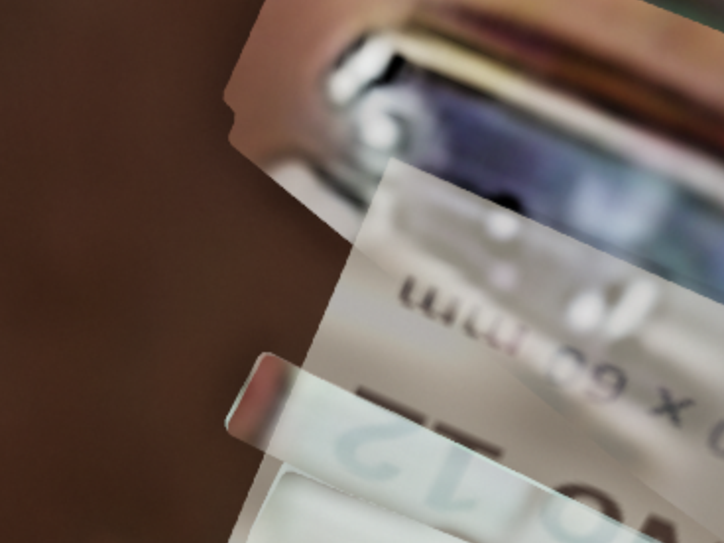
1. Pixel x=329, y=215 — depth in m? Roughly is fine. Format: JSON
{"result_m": 0.09}
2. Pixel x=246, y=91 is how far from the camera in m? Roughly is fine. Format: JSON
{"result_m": 0.09}
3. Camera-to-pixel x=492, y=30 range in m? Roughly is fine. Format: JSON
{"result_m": 0.09}
